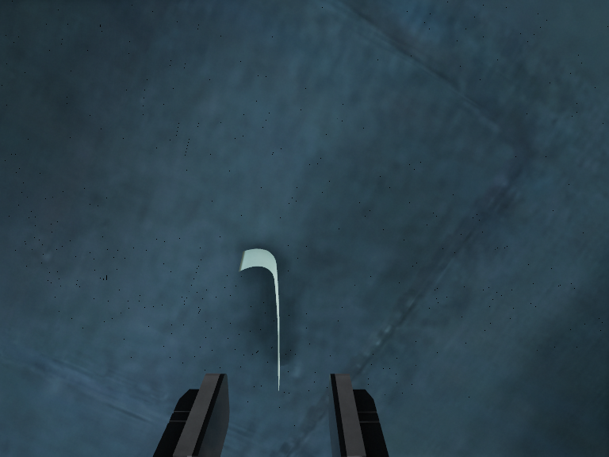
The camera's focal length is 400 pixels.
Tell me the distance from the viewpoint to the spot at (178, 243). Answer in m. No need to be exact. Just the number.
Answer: 0.19
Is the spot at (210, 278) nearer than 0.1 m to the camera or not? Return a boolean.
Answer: False
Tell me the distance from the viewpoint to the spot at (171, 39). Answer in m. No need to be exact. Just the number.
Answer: 0.16
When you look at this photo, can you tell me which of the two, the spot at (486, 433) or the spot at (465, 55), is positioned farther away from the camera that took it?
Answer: spot at (486, 433)
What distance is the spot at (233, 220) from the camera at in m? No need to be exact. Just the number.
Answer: 0.18
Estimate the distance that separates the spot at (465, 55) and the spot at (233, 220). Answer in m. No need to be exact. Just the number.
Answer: 0.12
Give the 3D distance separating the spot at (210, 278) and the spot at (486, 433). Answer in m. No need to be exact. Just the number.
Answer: 0.17
